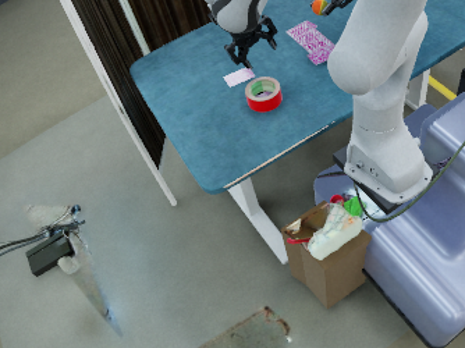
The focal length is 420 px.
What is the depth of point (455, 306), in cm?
105.0
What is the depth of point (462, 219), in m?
1.034
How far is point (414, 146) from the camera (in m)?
0.900
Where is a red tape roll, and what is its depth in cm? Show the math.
Location: (251, 87)
Edges: (246, 98), (280, 90)
Apparent span = √((280 − 246)² + (98 − 90)²) = 35 px
True span ≈ 9.8 cm
Distance = focal length × true span / apparent span = 420 × 9.8 / 35 = 117.6 cm
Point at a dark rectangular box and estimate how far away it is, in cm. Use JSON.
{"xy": [49, 256], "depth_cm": 179.5}
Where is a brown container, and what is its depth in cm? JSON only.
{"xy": [332, 254], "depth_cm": 123.2}
